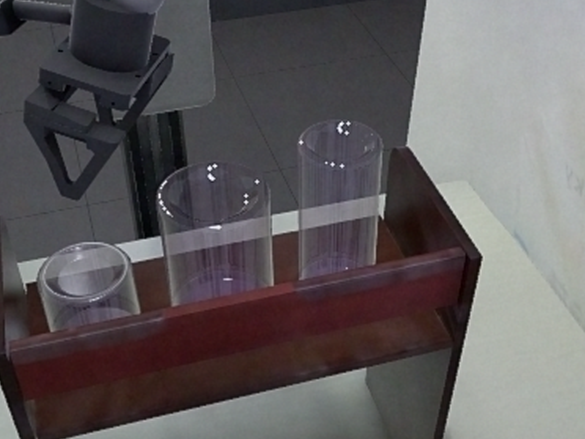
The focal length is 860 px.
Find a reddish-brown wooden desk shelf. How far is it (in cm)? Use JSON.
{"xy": [420, 357], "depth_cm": 87.8}
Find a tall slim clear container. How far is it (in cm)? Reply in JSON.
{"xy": [342, 148], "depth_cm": 71.8}
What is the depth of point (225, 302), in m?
0.67
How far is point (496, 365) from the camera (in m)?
1.12
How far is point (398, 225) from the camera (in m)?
0.88
